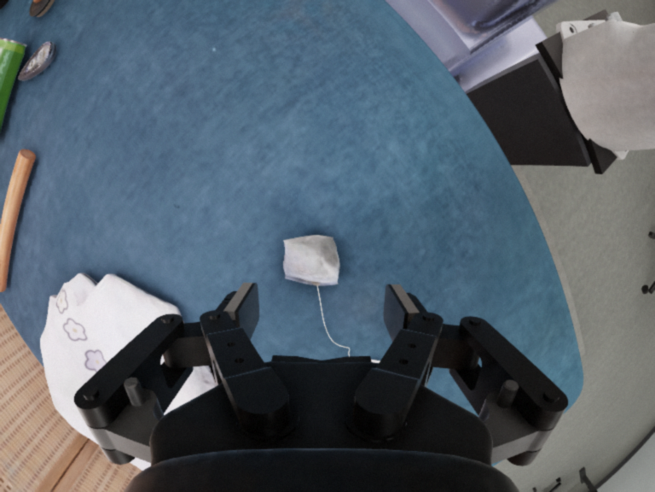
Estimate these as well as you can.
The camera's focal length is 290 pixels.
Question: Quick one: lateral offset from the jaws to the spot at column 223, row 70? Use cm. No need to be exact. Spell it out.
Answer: left nine centimetres

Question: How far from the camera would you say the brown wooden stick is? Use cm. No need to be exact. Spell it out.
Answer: twenty-two centimetres

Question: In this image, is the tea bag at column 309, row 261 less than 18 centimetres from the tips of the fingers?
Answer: yes

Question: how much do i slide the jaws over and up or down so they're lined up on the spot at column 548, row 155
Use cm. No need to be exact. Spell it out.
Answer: right thirty-one centimetres / up eleven centimetres

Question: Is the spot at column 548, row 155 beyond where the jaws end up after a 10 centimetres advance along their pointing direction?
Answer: yes

